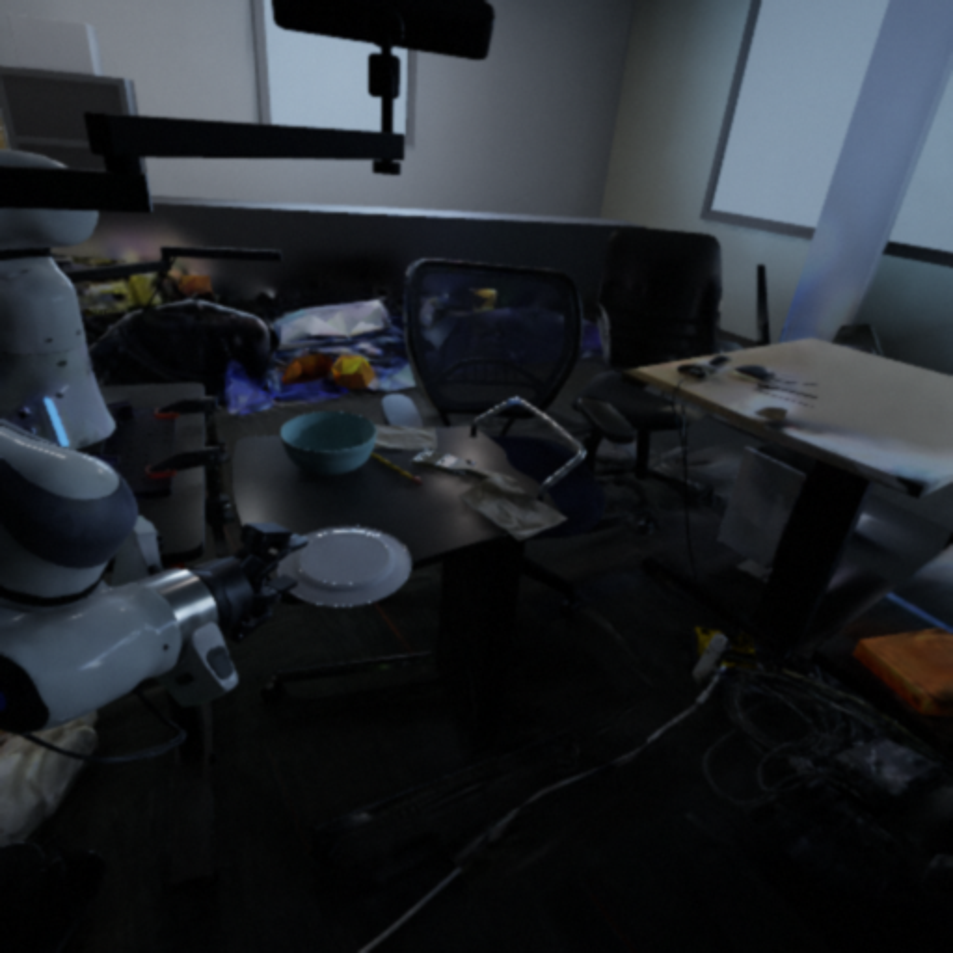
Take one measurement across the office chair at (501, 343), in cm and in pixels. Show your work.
Physical size ≈ 52.5 cm
Opposite edges: (405, 343), (582, 343)
Size in pixels = 582 - 405 = 177 px
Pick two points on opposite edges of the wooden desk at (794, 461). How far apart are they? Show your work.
Physical size ≈ 83.7 cm
Opposite edges: (782, 342), (812, 621)
Size in pixels = sqrt((812 - 782)^2 + (621 - 342)^2) = 281 px
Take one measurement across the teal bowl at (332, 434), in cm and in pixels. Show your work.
Physical size ≈ 15.5 cm
Opposite edges: (282, 442), (374, 442)
Size in pixels = 374 - 282 = 92 px
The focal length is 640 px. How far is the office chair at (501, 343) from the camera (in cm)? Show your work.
Distance from the camera = focal length * physical size / size in pixels = 640 * 52.5 / 177 = 189.8 cm
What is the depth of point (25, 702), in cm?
45.4
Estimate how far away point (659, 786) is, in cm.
143.8
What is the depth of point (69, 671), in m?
0.47
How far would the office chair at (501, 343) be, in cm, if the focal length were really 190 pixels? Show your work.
Distance from the camera = focal length * physical size / size in pixels = 190 * 52.5 / 177 = 56.4 cm
